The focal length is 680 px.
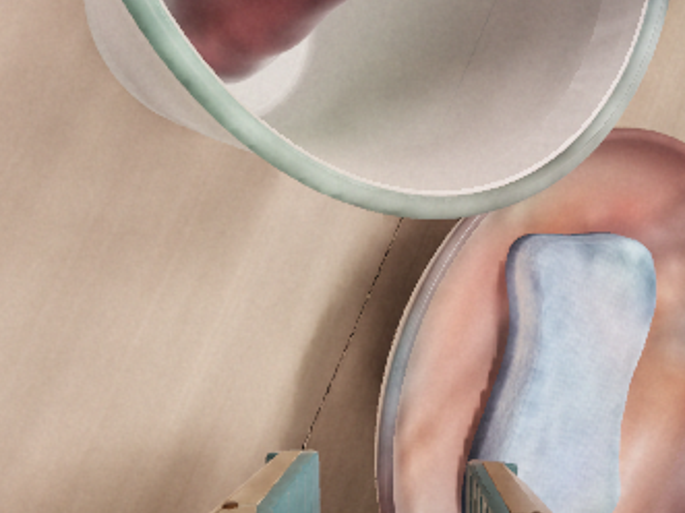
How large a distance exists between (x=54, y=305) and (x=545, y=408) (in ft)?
0.562

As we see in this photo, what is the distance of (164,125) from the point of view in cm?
20.9

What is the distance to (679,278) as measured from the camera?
293mm

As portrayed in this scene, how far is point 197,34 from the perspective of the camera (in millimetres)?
170

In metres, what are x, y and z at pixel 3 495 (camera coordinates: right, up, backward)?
(-0.094, -0.068, -0.201)

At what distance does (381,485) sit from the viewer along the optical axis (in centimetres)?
19.9

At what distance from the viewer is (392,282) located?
9.86 inches

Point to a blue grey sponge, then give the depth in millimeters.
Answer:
(578, 352), 255 millimeters

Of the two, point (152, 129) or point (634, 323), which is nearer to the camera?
point (152, 129)

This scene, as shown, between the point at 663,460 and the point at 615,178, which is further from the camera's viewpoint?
the point at 663,460

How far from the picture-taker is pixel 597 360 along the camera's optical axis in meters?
0.261

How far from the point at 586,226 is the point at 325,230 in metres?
0.114

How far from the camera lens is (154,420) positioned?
0.217 m

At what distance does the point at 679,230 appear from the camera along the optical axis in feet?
0.920

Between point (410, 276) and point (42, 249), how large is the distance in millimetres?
122

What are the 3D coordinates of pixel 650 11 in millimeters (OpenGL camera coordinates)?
(58, 46, -121)

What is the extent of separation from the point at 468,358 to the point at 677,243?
112mm
